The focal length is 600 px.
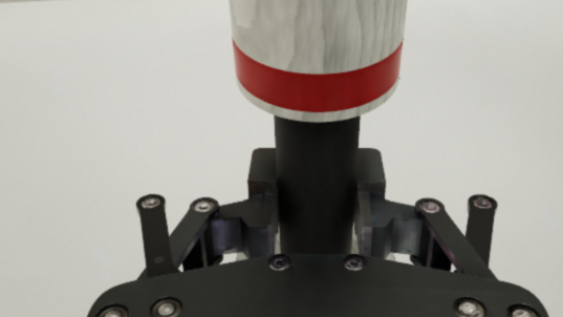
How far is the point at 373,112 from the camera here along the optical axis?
1.253 feet

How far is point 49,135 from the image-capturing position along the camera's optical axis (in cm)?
37.4

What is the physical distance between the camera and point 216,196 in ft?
1.087

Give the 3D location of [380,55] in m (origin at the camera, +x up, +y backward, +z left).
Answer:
(0.022, -0.128, -0.021)

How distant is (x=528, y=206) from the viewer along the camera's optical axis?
31.8 centimetres

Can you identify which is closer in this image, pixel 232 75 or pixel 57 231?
pixel 57 231

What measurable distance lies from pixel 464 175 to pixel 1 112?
0.951ft

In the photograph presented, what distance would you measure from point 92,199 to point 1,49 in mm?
187

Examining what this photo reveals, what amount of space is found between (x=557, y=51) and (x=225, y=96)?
242 mm

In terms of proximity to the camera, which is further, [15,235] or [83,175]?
[83,175]

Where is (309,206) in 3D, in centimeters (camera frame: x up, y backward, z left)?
(-1.3, -16.5, -0.8)

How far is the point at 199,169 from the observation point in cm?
34.8

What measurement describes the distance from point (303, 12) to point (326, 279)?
0.181 ft

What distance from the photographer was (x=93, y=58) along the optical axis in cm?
43.8

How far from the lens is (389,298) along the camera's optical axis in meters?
0.122

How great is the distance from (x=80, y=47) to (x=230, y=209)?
0.333 meters

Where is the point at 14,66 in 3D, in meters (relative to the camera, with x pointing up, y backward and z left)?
(0.065, -0.433, 0.188)

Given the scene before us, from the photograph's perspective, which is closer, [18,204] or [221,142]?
[18,204]

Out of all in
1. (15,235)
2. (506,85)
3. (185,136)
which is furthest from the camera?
(506,85)

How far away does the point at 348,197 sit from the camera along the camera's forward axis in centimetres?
16.9

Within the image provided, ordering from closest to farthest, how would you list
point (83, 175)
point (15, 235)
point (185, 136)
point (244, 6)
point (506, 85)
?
point (244, 6) < point (15, 235) < point (83, 175) < point (185, 136) < point (506, 85)

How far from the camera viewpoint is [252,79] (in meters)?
0.135

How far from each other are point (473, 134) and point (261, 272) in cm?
26.6
